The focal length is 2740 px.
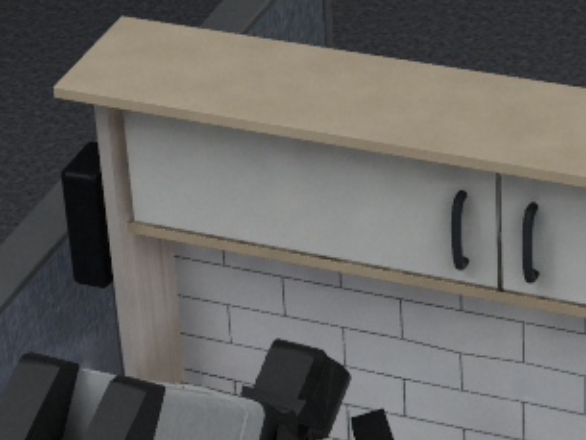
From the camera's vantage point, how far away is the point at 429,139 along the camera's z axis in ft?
6.197

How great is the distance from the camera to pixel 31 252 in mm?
2239

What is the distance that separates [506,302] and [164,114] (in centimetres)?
28.2

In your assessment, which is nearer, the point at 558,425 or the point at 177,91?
the point at 177,91

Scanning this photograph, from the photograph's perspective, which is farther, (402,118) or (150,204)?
(150,204)

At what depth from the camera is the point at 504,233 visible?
1.946 metres

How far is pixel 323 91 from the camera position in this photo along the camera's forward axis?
1954 mm

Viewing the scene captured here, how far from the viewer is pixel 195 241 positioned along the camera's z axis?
6.778 feet

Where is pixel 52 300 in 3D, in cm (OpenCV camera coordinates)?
(-19.9, 6.7, 226.7)

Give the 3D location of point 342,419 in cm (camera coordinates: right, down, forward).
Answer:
(4.0, 16.0, 218.6)

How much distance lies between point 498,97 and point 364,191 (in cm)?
12.3

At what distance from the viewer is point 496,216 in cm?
194.2

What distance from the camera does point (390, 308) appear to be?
2.106 m

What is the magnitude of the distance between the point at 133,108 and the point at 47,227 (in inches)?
13.06

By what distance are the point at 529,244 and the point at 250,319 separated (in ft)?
1.066

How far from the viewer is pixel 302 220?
2013 millimetres

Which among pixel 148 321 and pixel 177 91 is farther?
pixel 148 321

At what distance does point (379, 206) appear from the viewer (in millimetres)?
1978

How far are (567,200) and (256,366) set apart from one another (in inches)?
15.05

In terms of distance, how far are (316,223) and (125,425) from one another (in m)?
0.437

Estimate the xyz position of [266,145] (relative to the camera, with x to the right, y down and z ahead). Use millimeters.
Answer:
(-20, -54, 1991)
